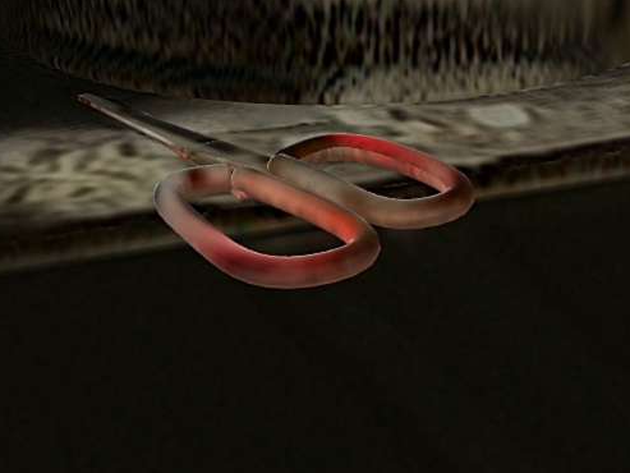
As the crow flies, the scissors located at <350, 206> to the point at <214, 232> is 5.3 cm.
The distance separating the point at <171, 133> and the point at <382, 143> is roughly 8.4 cm.
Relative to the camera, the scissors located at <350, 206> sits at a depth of 58.4 cm.
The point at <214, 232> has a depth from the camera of 55.7 cm.
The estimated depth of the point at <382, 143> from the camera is 62.4 cm.
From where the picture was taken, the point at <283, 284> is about 53.7 cm away.
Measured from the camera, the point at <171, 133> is 65.1 cm away.
